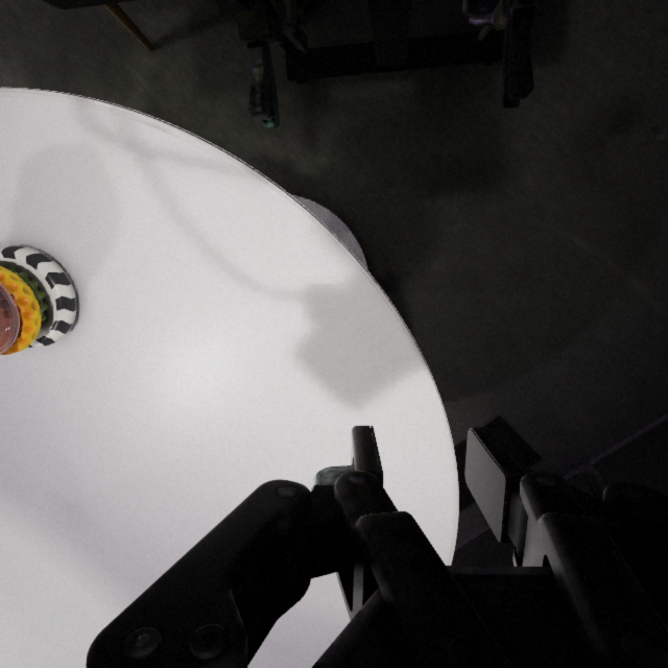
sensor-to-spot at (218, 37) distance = 1.3m.
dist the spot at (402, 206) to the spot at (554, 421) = 0.9m.
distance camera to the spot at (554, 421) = 1.6m.
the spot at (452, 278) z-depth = 1.5m.
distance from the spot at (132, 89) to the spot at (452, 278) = 1.2m.
